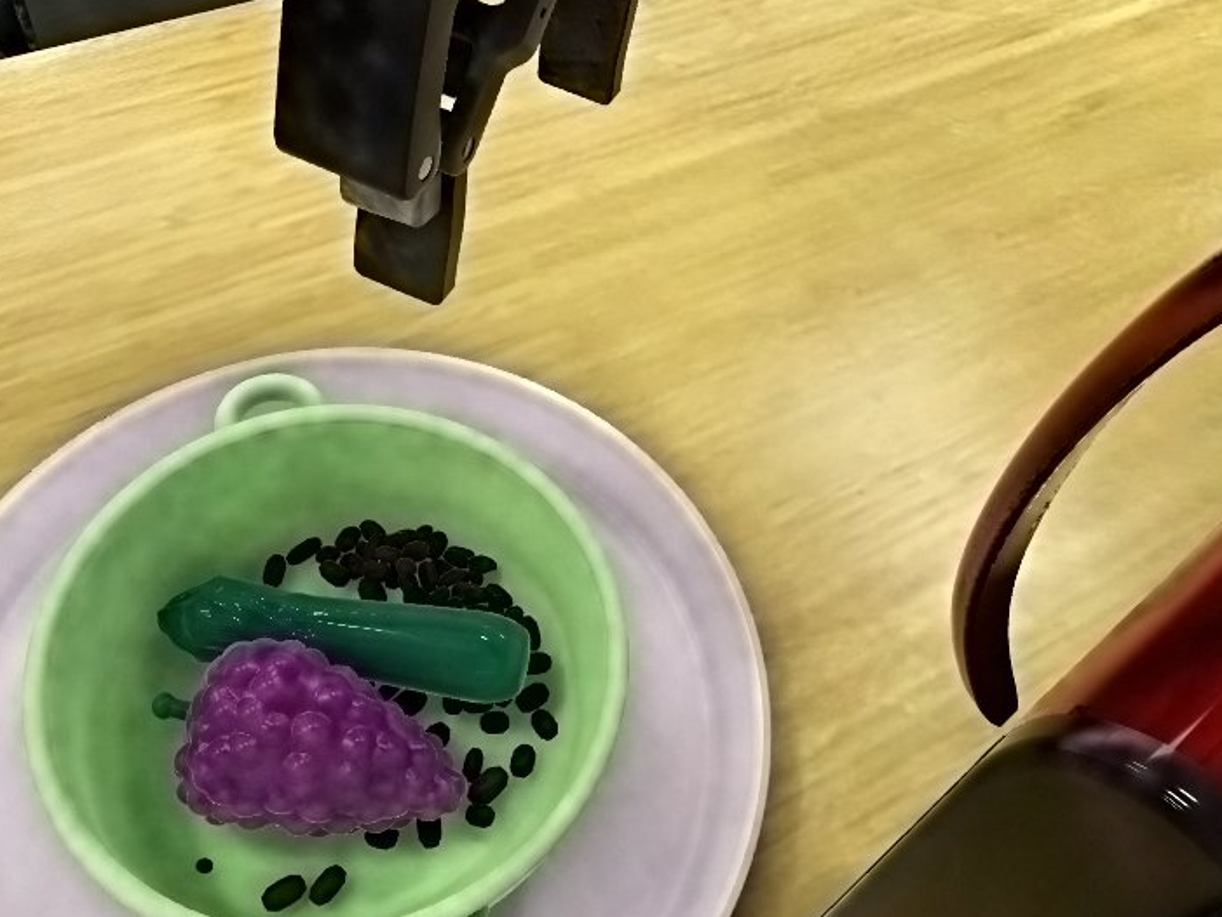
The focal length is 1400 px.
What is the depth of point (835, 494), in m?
0.50
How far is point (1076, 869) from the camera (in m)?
0.15
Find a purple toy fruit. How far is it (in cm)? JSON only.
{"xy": [365, 773], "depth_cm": 36.9}
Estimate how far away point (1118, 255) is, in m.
0.60
